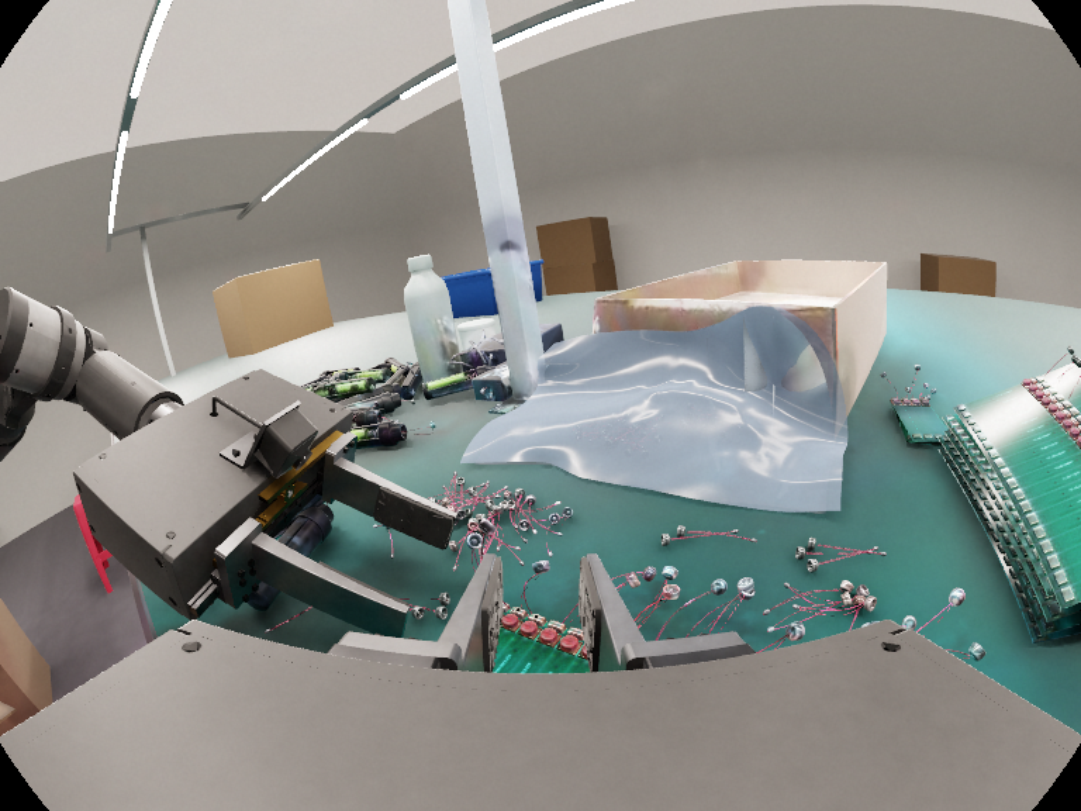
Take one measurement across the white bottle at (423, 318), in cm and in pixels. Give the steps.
Real size ≈ 6.2 cm
Edge pixels: (408, 322), (451, 313)
Size in pixels = √((451 - 408)² + (322 - 313)²) = 44 px
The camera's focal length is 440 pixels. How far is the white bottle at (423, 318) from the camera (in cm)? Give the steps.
Depth = focal length · real size / size in pixels = 440 · 6.2 / 44 = 62.0 cm
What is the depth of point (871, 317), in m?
0.400
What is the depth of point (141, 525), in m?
0.122
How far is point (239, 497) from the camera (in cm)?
16.2
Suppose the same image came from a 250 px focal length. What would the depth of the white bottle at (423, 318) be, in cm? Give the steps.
Depth = focal length · real size / size in pixels = 250 · 6.2 / 44 = 35.2 cm
